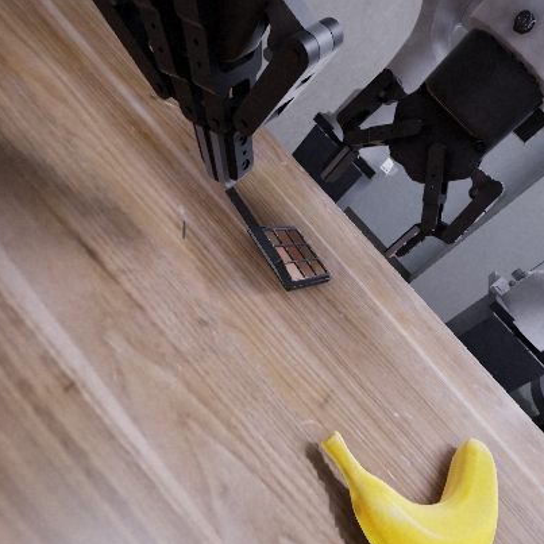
Input: Determine whether the banana near 460,543 or the eyeshadow palette near 298,257 is closer to the camera.
a: the eyeshadow palette b: the banana
Output: b
Input: Compare the spot at pixel 182,339 with the spot at pixel 168,3: which one is closer to the camera?
a: the spot at pixel 168,3 b: the spot at pixel 182,339
Output: a
Input: Which has the lower depth value, the spot at pixel 319,402 or the spot at pixel 72,433?
a: the spot at pixel 319,402 b: the spot at pixel 72,433
Output: b
Input: Check which of the spot at pixel 521,321 and the spot at pixel 332,298 is farther from the camera.
a: the spot at pixel 521,321 b: the spot at pixel 332,298
Output: a
Input: From the viewpoint of this shot, is the spot at pixel 355,485 under 9.5 centimeters away?
a: Yes b: No
Output: b
